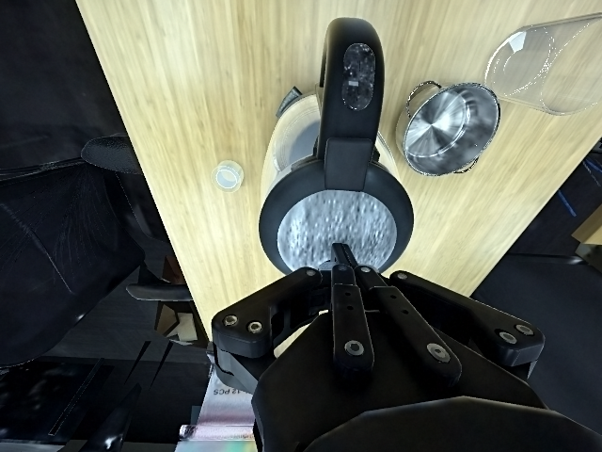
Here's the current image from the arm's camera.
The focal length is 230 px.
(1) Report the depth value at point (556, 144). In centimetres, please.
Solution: about 36.4 centimetres
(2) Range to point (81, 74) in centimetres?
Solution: about 95.7 centimetres
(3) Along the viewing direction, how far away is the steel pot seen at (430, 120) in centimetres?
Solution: about 34.5 centimetres
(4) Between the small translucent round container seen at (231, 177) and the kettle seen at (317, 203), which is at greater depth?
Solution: the small translucent round container
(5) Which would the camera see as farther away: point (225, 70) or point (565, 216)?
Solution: point (565, 216)
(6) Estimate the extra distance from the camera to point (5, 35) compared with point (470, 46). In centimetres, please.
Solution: about 59.1 centimetres
